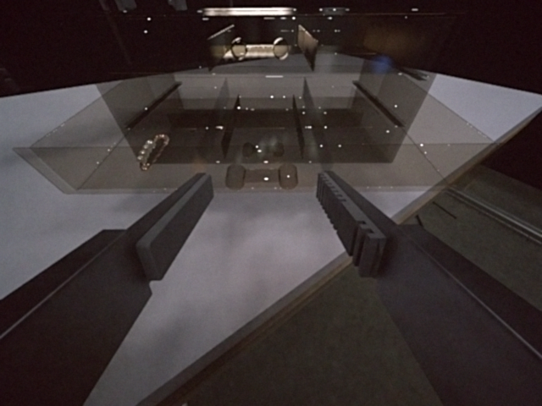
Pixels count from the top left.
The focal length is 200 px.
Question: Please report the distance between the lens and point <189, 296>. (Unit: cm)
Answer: 10.4

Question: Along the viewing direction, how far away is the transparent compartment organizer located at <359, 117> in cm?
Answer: 14.6

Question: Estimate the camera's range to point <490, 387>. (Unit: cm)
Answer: 2.4

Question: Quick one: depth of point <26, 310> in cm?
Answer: 2.5

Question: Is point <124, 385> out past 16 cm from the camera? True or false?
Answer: false

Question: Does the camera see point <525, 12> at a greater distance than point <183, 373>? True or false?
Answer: true

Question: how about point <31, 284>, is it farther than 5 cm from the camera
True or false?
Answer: false

